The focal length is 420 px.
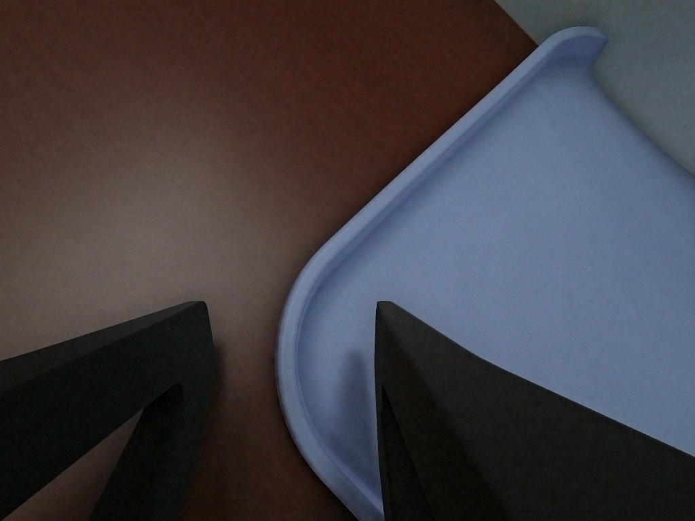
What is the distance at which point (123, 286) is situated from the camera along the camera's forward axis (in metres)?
0.092

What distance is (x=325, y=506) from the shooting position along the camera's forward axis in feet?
0.307

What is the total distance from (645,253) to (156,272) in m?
0.147

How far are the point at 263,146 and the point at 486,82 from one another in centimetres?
7.9

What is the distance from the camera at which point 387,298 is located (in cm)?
10.8

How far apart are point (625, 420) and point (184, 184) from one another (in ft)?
0.443

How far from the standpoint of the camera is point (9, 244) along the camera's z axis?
0.088 metres

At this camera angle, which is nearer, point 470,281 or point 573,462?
point 573,462

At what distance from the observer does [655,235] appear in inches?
5.60

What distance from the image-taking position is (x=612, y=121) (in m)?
0.150

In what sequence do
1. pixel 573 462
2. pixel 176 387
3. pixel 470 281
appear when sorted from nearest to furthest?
1. pixel 573 462
2. pixel 176 387
3. pixel 470 281

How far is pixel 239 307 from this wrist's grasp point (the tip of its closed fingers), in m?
0.027

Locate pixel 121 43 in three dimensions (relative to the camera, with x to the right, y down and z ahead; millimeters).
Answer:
(-56, -54, 106)

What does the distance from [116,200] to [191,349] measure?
0.163 ft

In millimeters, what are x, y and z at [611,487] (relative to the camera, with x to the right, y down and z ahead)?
(13, 11, 20)

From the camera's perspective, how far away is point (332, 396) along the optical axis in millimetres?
98

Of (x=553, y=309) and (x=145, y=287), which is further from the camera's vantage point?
(x=553, y=309)

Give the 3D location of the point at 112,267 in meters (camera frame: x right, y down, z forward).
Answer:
(-0.051, 0.002, 0.093)

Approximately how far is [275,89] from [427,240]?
5.8 cm

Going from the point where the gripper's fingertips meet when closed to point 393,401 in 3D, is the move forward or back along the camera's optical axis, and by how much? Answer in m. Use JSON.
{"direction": "back", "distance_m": 0.026}

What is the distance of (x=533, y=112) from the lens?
13.9cm

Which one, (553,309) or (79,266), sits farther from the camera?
(553,309)

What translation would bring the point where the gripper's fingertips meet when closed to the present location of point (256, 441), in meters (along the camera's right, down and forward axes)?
(-0.010, 0.027, 0.017)

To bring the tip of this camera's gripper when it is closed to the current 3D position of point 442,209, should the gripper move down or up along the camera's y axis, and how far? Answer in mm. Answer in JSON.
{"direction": "up", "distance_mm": 27}

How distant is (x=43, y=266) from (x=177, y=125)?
4.4 cm

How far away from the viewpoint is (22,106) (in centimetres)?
9.5

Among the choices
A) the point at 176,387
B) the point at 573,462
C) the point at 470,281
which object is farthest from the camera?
the point at 470,281
